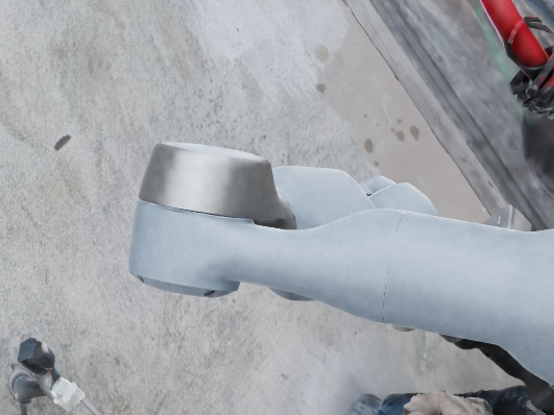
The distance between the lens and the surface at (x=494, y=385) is 3.67 m.
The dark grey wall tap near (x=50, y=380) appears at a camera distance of 3.19 m.
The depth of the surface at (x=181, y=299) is 3.40 m.
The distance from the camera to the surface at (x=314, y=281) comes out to 2.72 m.
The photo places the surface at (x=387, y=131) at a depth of 3.62 m.
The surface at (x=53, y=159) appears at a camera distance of 3.31 m.
